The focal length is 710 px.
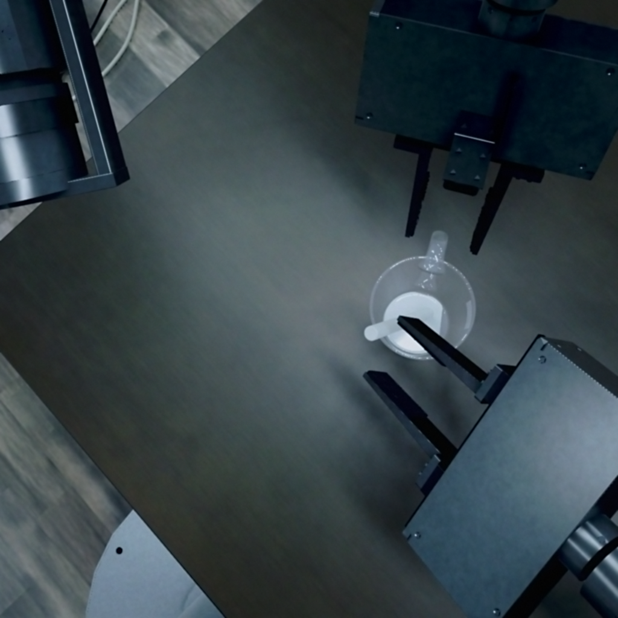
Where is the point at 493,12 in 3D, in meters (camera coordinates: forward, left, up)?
(0.412, -0.108, 0.173)

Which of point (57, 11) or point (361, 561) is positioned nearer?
point (57, 11)

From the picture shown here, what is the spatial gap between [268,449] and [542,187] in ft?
1.174

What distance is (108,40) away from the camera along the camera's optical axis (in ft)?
5.255

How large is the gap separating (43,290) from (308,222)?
0.891ft

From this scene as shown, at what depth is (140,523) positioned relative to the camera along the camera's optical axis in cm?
115.2

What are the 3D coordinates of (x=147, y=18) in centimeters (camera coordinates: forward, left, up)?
(160.1, 36.6, 65.8)

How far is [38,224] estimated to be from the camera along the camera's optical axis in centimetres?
71.3

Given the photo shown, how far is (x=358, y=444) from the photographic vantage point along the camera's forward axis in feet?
2.135

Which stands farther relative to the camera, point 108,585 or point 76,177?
point 108,585

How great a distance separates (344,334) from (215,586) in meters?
0.258

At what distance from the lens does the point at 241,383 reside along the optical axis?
26.35 inches

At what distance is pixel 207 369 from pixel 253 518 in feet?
0.474

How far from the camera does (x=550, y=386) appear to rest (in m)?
0.410

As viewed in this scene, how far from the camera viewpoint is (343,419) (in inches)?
25.80

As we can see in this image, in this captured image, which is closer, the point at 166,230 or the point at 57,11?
the point at 57,11

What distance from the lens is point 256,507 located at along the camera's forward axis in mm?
650
